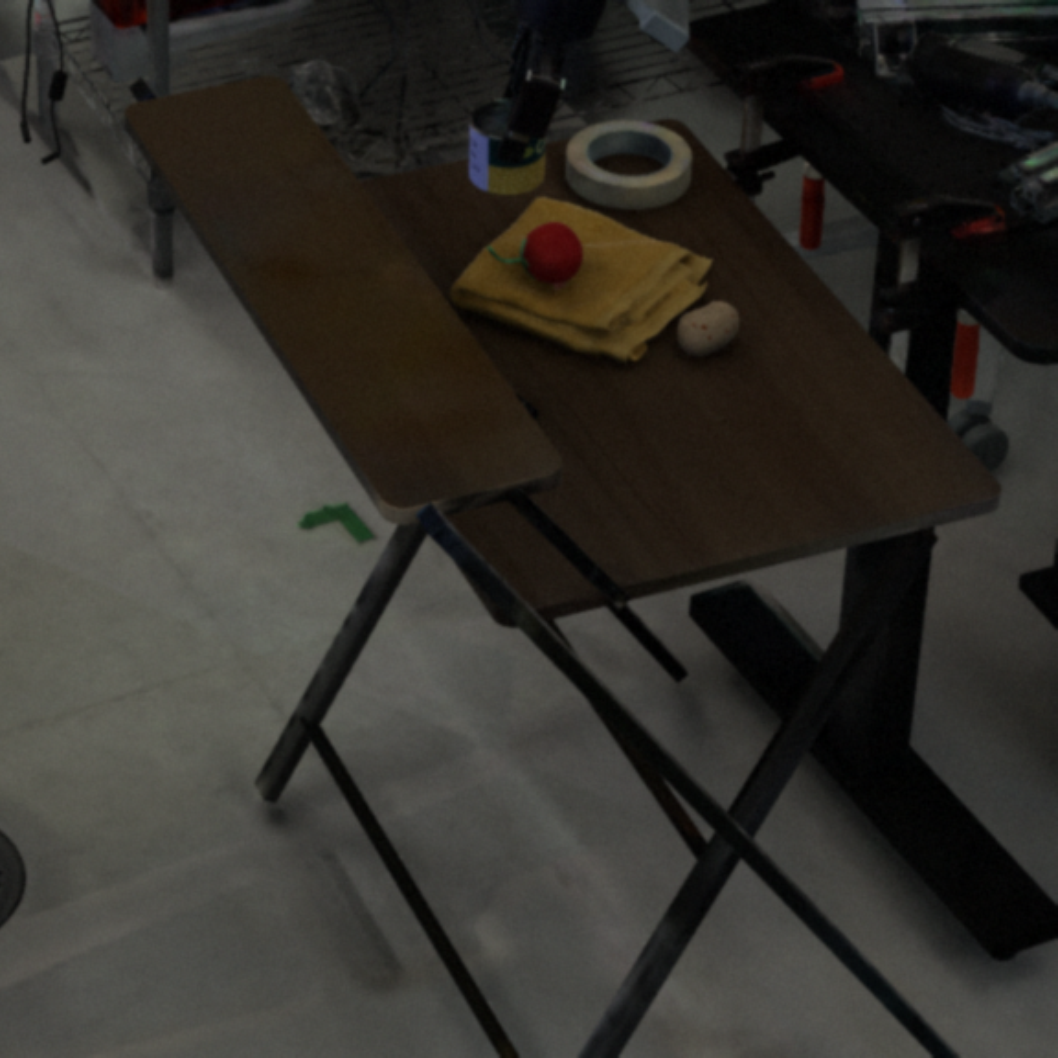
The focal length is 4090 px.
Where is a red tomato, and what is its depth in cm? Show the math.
Location: (540, 248)
Endpoints: (525, 271), (551, 222)
Size in pixels = √((551 - 525)² + (271 - 222)²) = 55 px
True size ≈ 4.7 cm
Distance = focal length · true size / size in pixels = 4090 · 4.7 / 55 = 349.5 cm
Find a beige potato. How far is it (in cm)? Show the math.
Location: (697, 329)
Endpoints: (679, 341), (738, 316)
Size in pixels = √((738 - 679)² + (341 - 316)²) = 64 px
True size ≈ 5.5 cm
Distance = focal length · true size / size in pixels = 4090 · 5.5 / 64 = 351.5 cm
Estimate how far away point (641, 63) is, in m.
5.265
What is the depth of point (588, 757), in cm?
414.9
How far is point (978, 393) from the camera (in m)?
4.512
